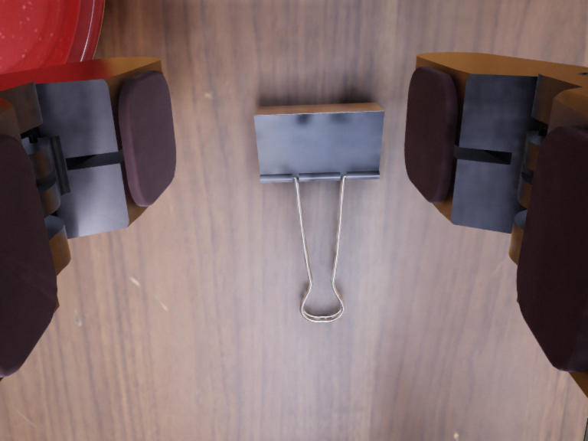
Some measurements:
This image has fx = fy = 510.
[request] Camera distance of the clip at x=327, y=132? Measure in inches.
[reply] 8.0in
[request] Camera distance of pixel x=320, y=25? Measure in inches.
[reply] 8.4in
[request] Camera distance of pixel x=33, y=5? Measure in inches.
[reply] 8.4in
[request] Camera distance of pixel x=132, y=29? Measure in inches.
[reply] 8.5in
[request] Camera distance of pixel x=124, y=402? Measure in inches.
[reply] 10.2in
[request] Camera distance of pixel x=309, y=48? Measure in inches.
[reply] 8.5in
